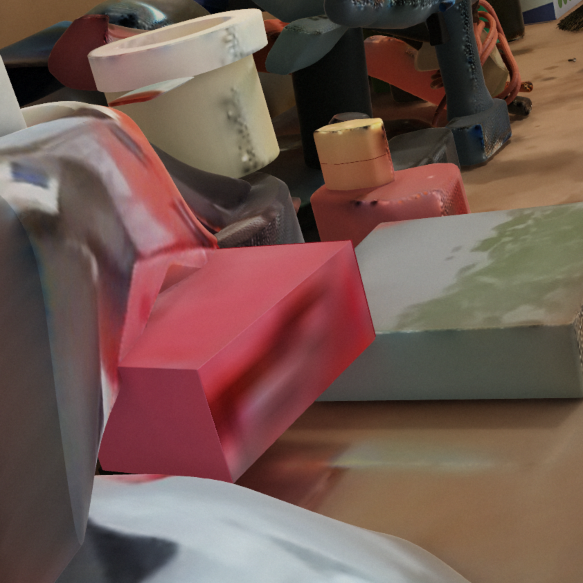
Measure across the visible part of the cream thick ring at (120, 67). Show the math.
Real size ≈ 11.6 cm
Opposite edges: (93, 75), (264, 27)
Apparent size = √((264 - 93)² + (75 - 27)²) = 178 px
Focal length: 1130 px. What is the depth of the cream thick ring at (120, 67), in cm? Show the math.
Depth = focal length × real size / apparent size = 1130 × 11.6 / 178 = 73.6 cm
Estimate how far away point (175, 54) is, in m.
0.70
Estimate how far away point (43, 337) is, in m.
0.43
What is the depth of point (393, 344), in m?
0.63
